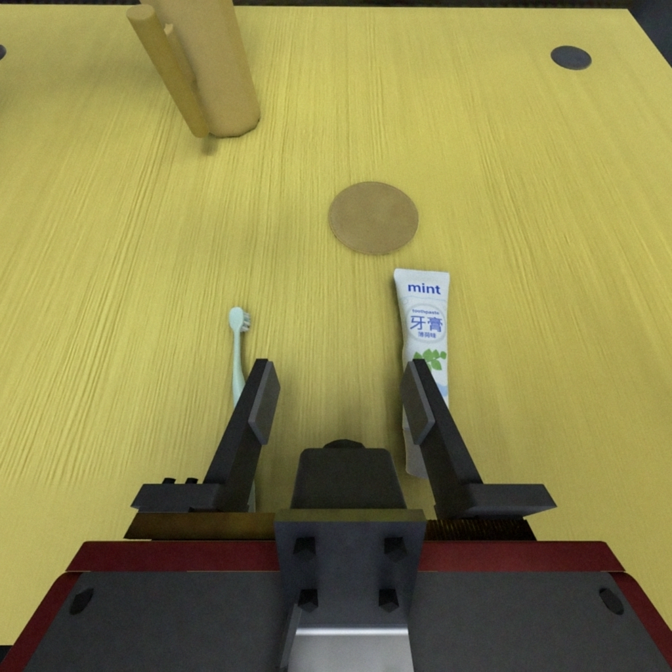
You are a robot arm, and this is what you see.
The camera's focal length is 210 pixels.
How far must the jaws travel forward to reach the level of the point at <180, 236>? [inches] around 6 inches
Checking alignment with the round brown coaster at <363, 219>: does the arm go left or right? right
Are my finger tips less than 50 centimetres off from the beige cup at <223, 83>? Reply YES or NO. YES
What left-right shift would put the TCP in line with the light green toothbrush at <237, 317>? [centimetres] left by 9 centimetres
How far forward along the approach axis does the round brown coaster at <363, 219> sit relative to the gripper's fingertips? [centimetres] around 18 centimetres
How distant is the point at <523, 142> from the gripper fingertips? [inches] around 15 inches
